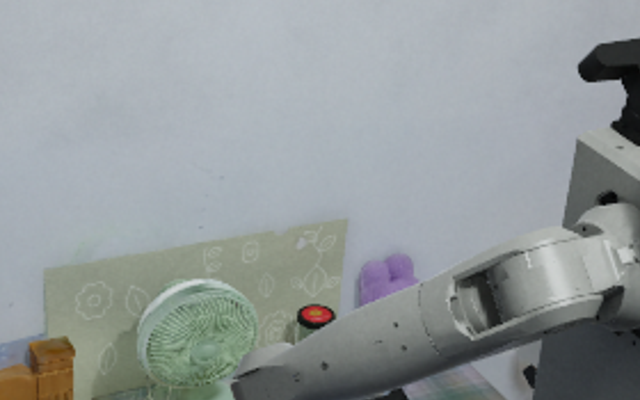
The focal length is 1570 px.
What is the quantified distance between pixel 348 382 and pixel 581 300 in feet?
1.045

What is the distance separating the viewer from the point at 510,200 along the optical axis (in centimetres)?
324.0

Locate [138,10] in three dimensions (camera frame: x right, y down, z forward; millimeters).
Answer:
(-306, -319, 2648)

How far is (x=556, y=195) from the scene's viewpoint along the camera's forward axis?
129.71 inches

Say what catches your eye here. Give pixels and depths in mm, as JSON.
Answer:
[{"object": "light green desk fan", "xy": [188, 353], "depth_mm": 2719}]

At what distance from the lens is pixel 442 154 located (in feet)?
10.165

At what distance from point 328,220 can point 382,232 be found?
0.135 metres

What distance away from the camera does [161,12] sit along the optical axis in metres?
2.670

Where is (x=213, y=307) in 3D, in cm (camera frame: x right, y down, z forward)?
(-18.6, 18.8, 273.9)

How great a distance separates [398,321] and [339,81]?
1.052 meters

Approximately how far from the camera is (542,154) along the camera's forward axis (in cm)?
322.4

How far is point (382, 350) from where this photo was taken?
1.929 metres

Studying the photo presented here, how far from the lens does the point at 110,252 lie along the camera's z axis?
2839 millimetres

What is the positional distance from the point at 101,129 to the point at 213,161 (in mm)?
237

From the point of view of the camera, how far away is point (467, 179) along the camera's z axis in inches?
124.36
